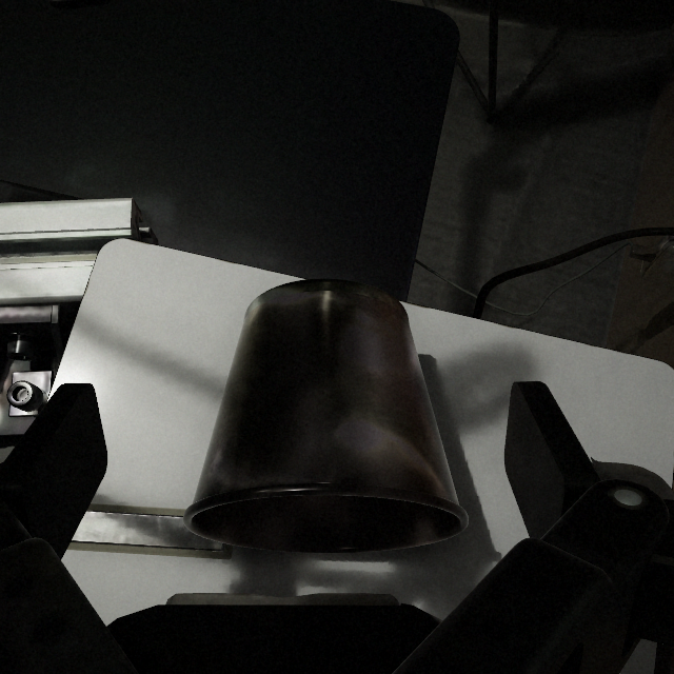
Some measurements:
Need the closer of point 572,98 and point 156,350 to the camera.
Point 156,350
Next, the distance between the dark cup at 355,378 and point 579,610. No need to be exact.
About 10 cm
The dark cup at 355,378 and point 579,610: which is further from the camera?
The dark cup at 355,378
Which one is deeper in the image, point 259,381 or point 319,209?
Point 319,209
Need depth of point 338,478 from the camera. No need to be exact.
About 16 cm
